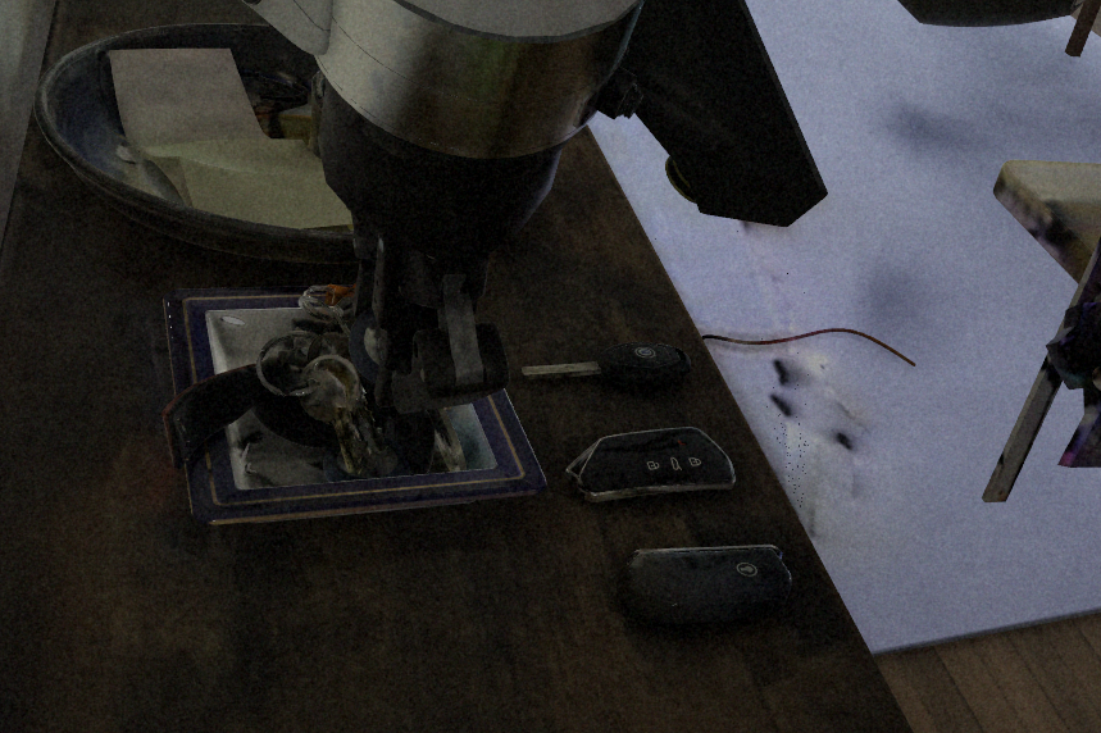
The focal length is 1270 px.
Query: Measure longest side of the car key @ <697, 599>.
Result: 7.2 centimetres
